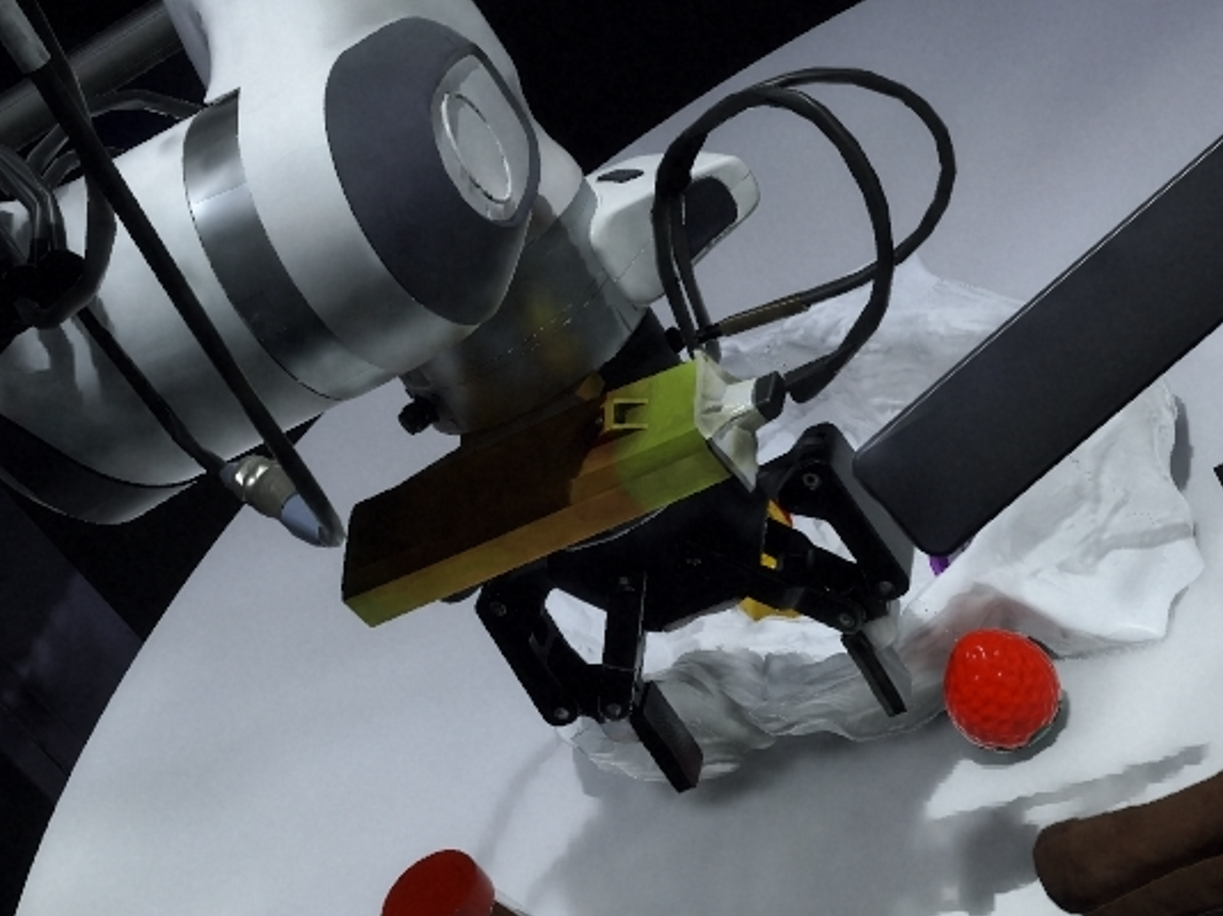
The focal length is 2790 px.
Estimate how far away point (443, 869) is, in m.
1.053
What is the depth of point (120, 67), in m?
1.882
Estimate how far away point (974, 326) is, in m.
1.189
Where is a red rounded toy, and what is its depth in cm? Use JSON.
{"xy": [999, 713], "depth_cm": 105.6}
